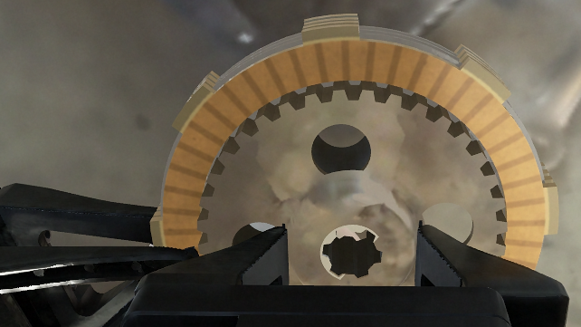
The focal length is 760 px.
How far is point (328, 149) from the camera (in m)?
0.234
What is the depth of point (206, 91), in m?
0.213
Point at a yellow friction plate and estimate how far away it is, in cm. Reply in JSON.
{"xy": [452, 86], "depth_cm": 21.1}
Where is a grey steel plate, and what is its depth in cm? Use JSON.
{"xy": [459, 63], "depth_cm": 21.2}
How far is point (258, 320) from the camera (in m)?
0.128
